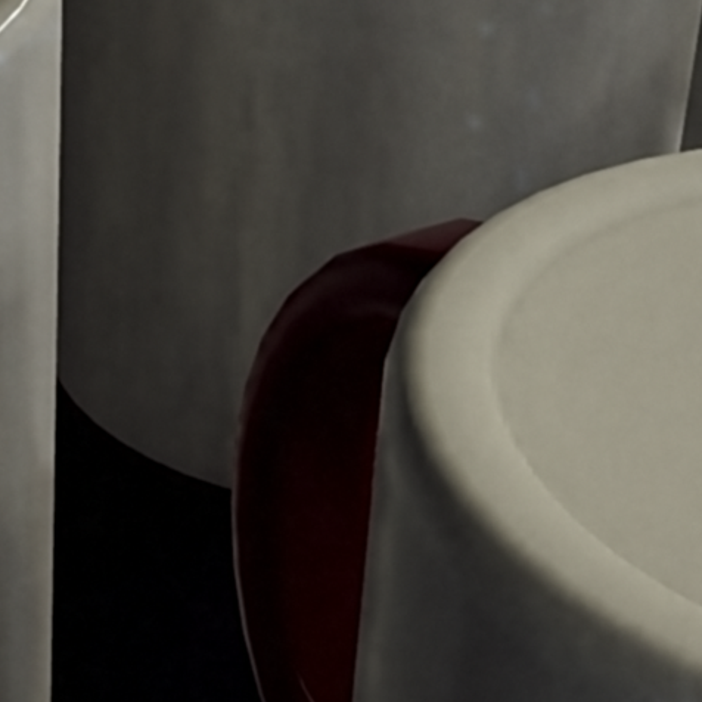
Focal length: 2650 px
- What's the distance from my viewpoint to point [422, 236]? In m, please. Use a full sentence.
- Point [422, 236] appears at a camera distance of 0.227 meters.
- What's the distance from my viewpoint to point [235, 413]? In m, please. Use a full sentence.
- Point [235, 413] appears at a camera distance of 0.324 meters.
- What's the distance from my viewpoint to point [6, 68]? In m, please. Use a full sentence.
- Point [6, 68] appears at a camera distance of 0.225 meters.
- What's the distance from my viewpoint to point [24, 649]? In m, please. Use a full sentence.
- Point [24, 649] appears at a camera distance of 0.263 meters.
- What's the distance from my viewpoint to point [155, 102]? In m, please. Use a full sentence.
- Point [155, 102] appears at a camera distance of 0.310 meters.
- What's the distance from my viewpoint to point [674, 219]? In m, please. Use a full sentence.
- Point [674, 219] appears at a camera distance of 0.205 meters.
- Does the gap between the lens and point [279, 276] exceed 0.55 meters?
- Nope.
- distance point [235, 413] and point [6, 68]
In m, please. Use a full sentence.
- A string stretched from point [235, 413] to point [6, 68] would measure 0.106 meters.
